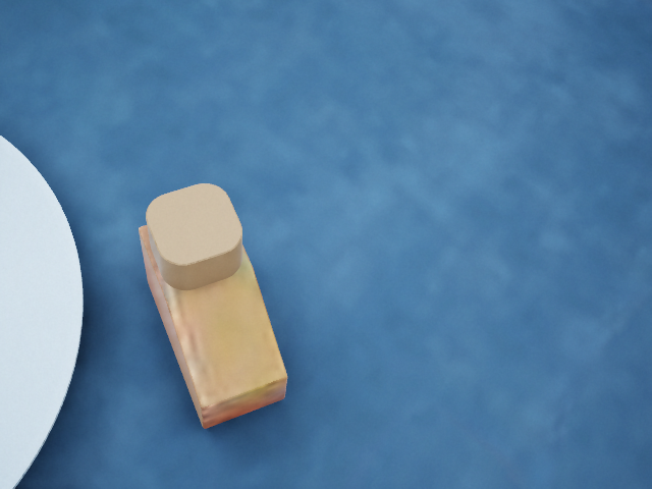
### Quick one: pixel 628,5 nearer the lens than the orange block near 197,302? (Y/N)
N.

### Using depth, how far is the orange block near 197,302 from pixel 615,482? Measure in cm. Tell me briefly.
A string stretched from the orange block near 197,302 to pixel 615,482 would measure 15.8 cm.

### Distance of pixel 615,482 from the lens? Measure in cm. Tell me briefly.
The z-distance from the camera to pixel 615,482 is 31.4 cm.

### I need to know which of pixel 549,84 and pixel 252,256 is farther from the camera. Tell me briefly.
Checking pixel 549,84 against pixel 252,256, the farther from the camera turns out to be pixel 549,84.

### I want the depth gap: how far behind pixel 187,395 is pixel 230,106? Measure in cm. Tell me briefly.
The front-to-back separation from pixel 187,395 back to pixel 230,106 is 6.6 cm.

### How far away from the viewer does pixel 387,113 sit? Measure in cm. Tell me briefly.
From where the picture was taken, pixel 387,113 is about 38.8 cm away.

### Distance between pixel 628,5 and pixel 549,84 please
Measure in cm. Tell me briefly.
The estimated distance from pixel 549,84 to pixel 628,5 is 6.9 cm.

